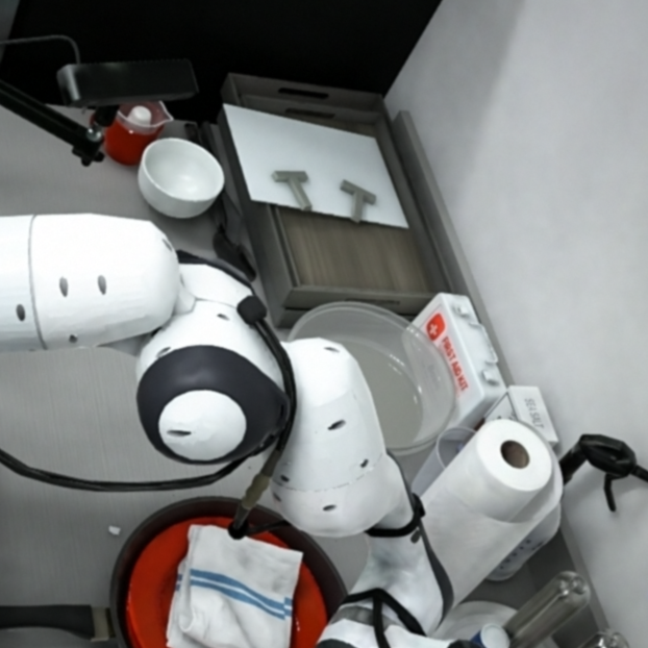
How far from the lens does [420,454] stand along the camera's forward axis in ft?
6.30

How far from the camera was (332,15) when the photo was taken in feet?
7.06

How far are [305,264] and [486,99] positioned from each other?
38.8cm

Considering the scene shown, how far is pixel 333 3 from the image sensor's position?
213.1 cm

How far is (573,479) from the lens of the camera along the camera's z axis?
1.81 m

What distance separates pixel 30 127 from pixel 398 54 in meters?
0.65

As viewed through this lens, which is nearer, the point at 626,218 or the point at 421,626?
the point at 421,626

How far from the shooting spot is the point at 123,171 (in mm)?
2042

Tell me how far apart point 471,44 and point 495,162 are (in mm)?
214

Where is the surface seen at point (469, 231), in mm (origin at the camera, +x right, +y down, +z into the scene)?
(231, -147, 2079)

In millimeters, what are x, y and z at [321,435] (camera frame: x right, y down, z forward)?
(-2, 95, 1100)

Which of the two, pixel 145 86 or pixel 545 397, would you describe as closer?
pixel 145 86

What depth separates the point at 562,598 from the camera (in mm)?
1580

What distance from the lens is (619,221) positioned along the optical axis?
5.746ft

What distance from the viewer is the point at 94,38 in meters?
2.07

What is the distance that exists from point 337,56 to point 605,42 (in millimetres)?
572

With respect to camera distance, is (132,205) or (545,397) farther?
(132,205)
